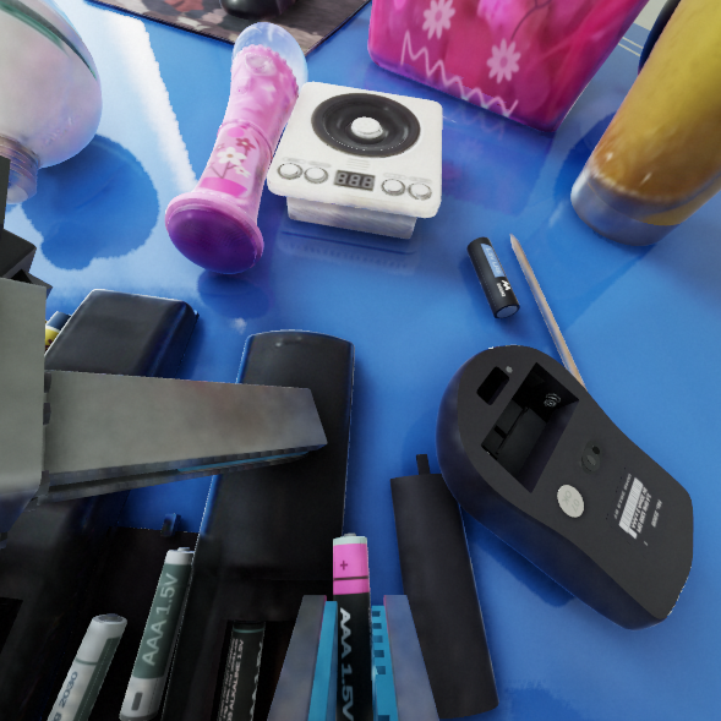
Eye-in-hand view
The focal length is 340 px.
real distance the black computer mouse at pixel (506, 402) to the pink toy microphone at pixel (272, 92) (cm) = 22.5
extra depth of the point at (316, 29) over the black computer mouse at pixel (506, 402) (cm) = 20.1
Euclidean the white toy stove at pixel (362, 171)–the point at (649, 96) (cm) = 15.4
